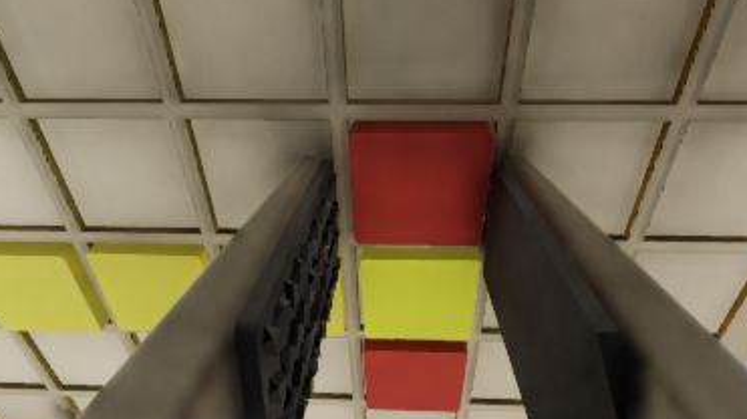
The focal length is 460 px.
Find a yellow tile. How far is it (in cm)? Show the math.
Pixel: (407, 293)
Edge pixels: (362, 292), (477, 295)
Apparent size = √((477 − 362)² + (295 − 292)²) = 115 px
Actual size ≈ 2.5 cm
Depth = focal length × actual size ÷ apparent size = 460 × 2.5 ÷ 115 = 10.0 cm
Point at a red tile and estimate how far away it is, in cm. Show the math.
Pixel: (441, 178)
Edge pixels: (350, 183), (488, 183)
Apparent size = 488 − 350 = 138 px
Actual size ≈ 2.5 cm
Depth = focal length × actual size ÷ apparent size = 460 × 2.5 ÷ 138 = 8.3 cm
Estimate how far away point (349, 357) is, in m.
0.12
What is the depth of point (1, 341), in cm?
12.4
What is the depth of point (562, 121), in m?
0.08
